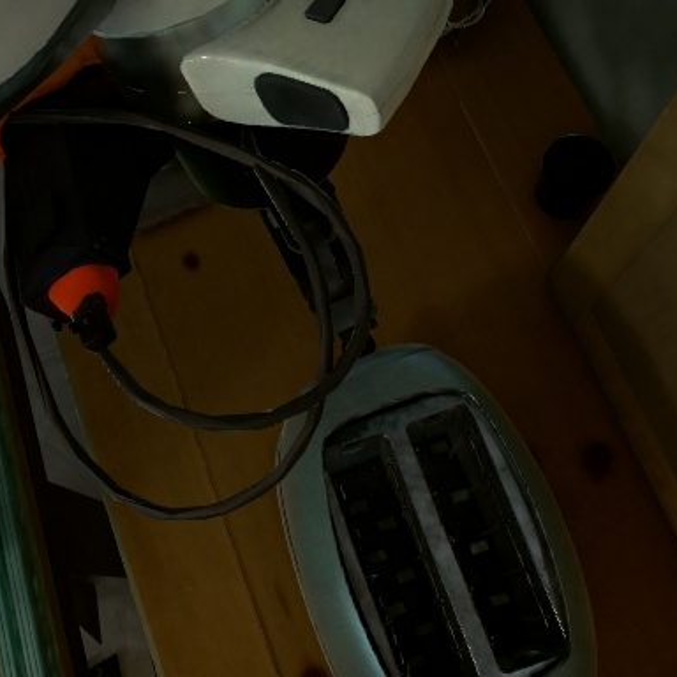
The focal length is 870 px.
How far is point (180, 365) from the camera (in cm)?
70.6
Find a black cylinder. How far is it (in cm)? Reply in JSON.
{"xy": [570, 180], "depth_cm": 68.1}
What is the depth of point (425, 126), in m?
0.755
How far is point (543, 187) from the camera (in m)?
0.696
